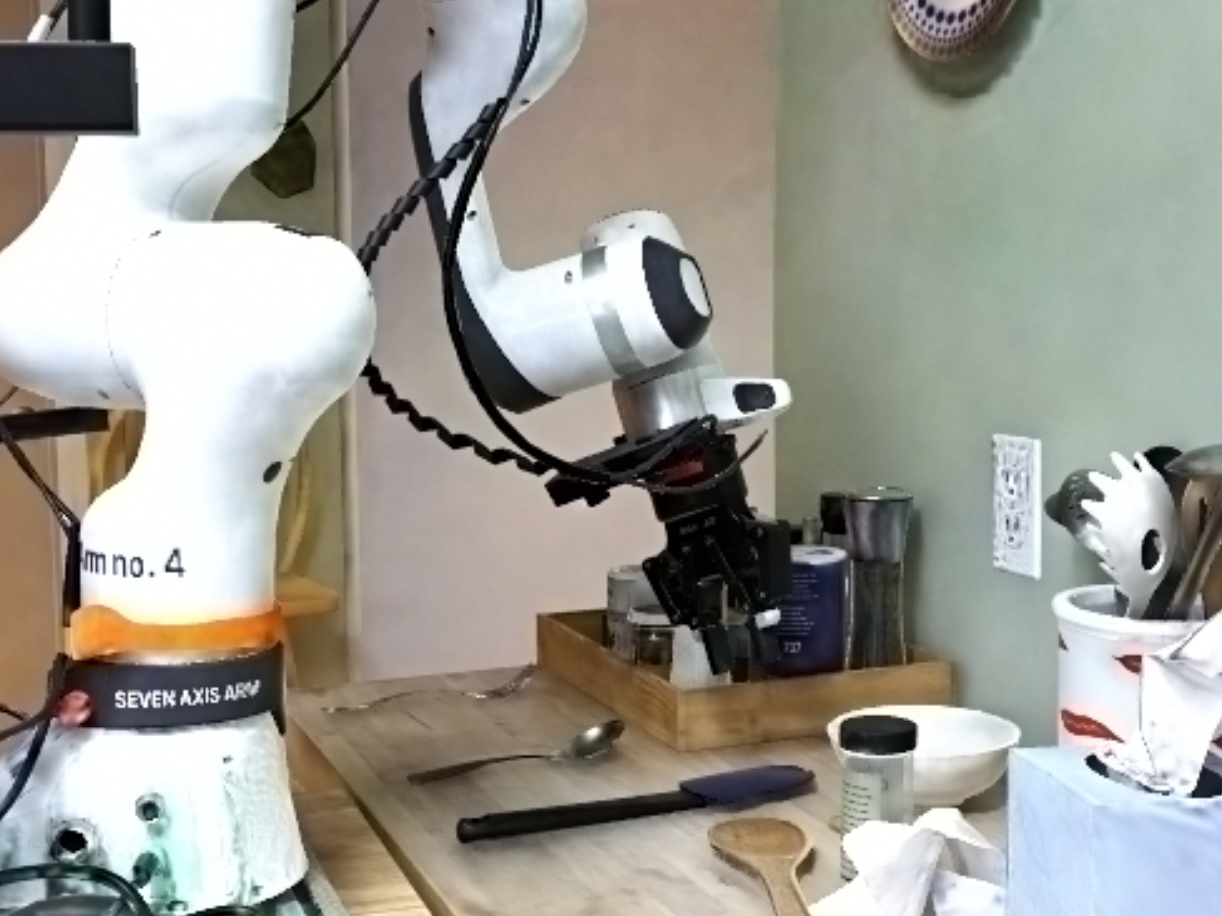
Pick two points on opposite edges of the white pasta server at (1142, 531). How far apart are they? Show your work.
Actual size ≈ 4.9 cm
Edge pixels: (1099, 541), (1176, 524)
Size in pixels = sqrt((1176 - 1099)^2 + (541 - 524)^2) = 79 px
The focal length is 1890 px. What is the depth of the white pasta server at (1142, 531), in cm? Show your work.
Depth = focal length * actual size / size in pixels = 1890 * 4.9 / 79 = 117.2 cm
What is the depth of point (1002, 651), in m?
1.588
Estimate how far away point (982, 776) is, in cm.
137.0
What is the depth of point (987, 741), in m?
1.453
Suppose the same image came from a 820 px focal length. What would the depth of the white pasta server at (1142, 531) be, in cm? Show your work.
Depth = focal length * actual size / size in pixels = 820 * 4.9 / 79 = 50.9 cm
